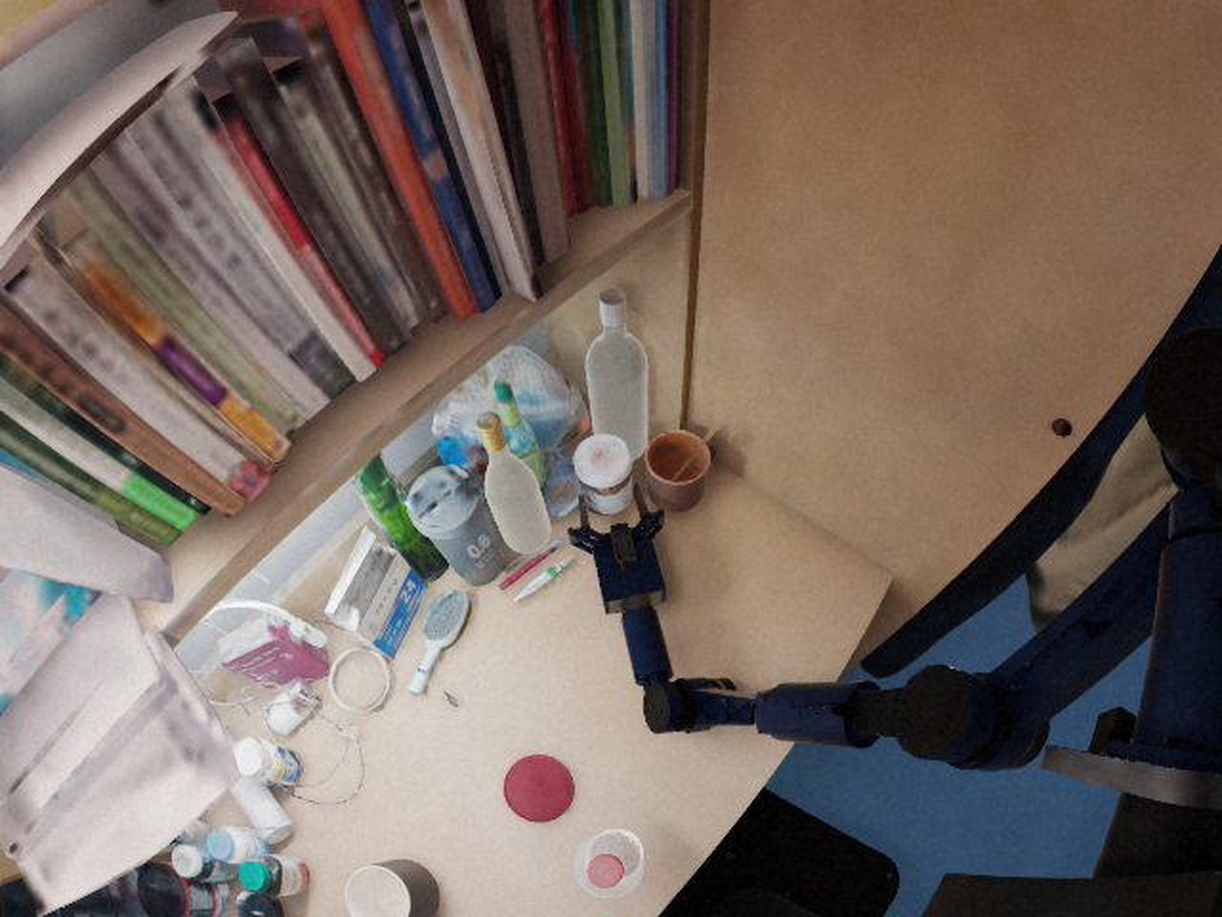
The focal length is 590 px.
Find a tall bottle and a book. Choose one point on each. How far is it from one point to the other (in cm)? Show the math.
Tall bottle: pixel (506, 470), depth ≈ 72.1 cm
Book: pixel (344, 117), depth ≈ 30.0 cm
Offset in the image plane ≈ 23.3 cm
Depth offset = 72.1 - 30.0 = 42.1 cm
Straight-line distance = √(offset in the image plane² + depth offset²) = √(23.3² + 42.1²) = 48.1 cm
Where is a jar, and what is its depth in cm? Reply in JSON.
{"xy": [594, 497], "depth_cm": 84.9}
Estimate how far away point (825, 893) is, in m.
0.823
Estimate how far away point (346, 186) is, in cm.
34.5
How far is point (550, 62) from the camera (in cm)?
41.4
